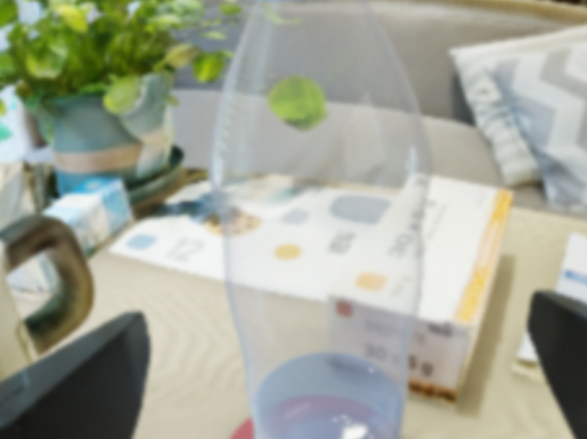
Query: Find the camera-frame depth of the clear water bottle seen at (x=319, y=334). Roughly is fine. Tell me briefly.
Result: It's roughly 14 cm from the lens.
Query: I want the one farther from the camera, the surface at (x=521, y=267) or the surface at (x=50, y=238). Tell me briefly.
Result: Farther: the surface at (x=521, y=267)
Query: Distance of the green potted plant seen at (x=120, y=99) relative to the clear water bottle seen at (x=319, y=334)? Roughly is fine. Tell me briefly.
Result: Roughly 34 cm.
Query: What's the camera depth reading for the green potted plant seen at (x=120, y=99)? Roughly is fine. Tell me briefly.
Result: I'd say 42 cm.
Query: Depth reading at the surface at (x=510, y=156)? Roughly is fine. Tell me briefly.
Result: Estimated at 103 cm.
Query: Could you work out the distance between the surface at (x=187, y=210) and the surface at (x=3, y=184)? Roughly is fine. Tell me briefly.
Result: Looks like 21 cm.
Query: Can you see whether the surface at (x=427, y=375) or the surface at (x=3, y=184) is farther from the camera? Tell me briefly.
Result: My answer is the surface at (x=3, y=184).
